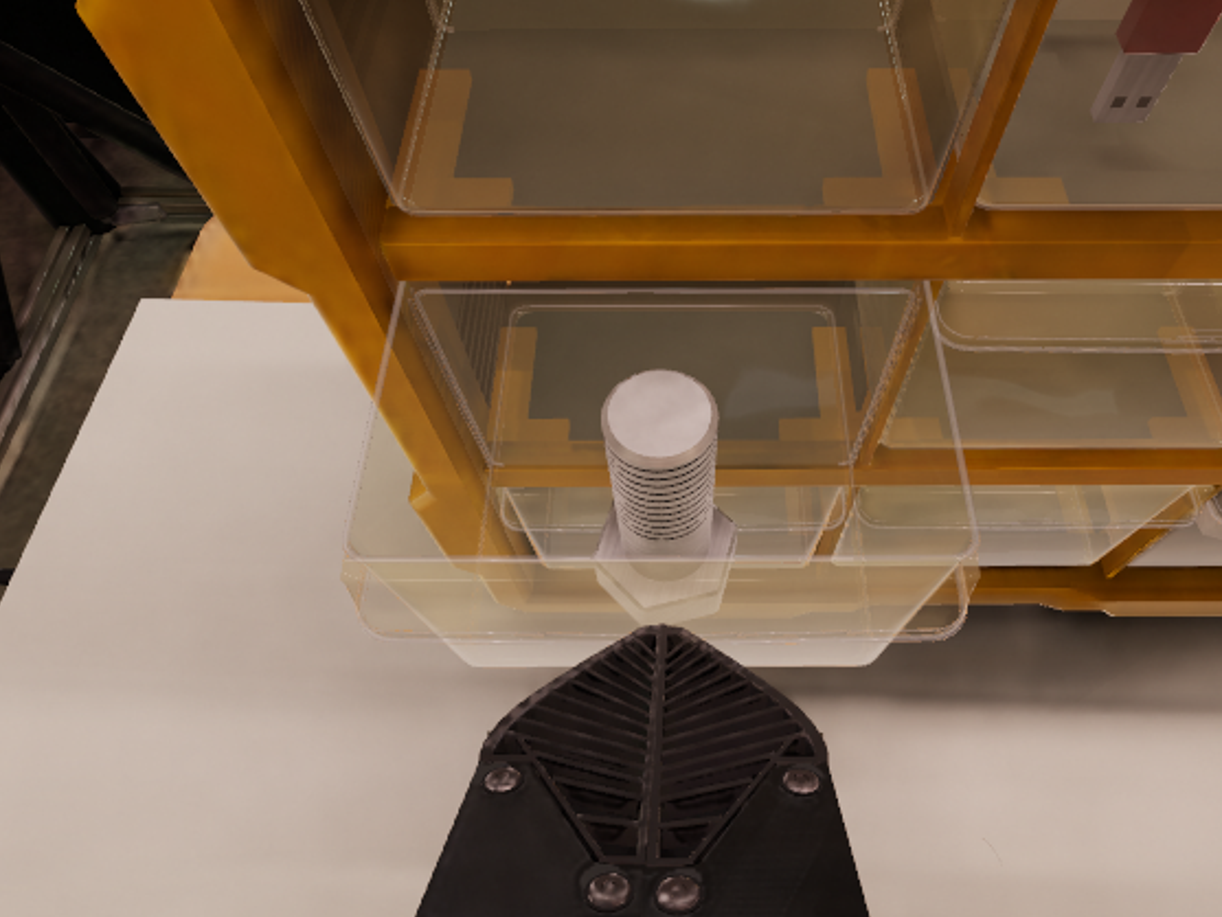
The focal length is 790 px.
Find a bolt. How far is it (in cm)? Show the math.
Position in the image: (661, 413)
Edge pixels: (608, 461), (714, 461)
Size in the image = 714 - 608 = 106 px
Real size: about 2.2 cm
Depth = focal length * real size / size in the image = 790 * 2.2 / 106 = 16.4 cm
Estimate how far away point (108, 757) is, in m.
0.322
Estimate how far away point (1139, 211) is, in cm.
16.8
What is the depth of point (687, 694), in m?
0.122
